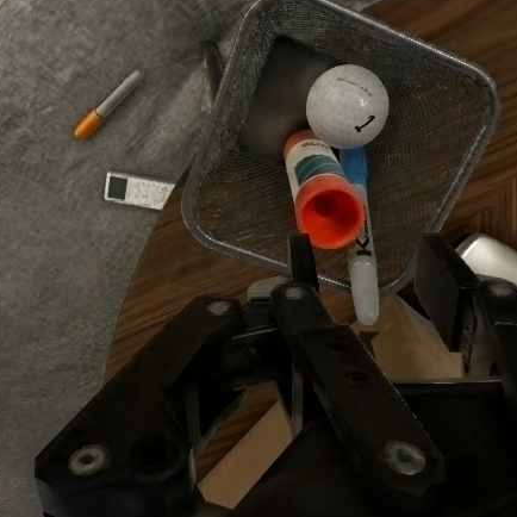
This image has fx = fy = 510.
The camera is separated from the glue stick seen at column 316, row 182 by 207 mm.
The camera is separated from the pen holder seen at column 285, row 117 by 292 mm.
The camera is separated from the golf ball seen at column 336, row 100 by 249 mm.
The width across the golf ball seen at column 336, row 100 works out to 41 mm.
The straight-line distance between the glue stick seen at column 316, row 182 and the golf ball seen at column 336, row 100 is 62 mm.
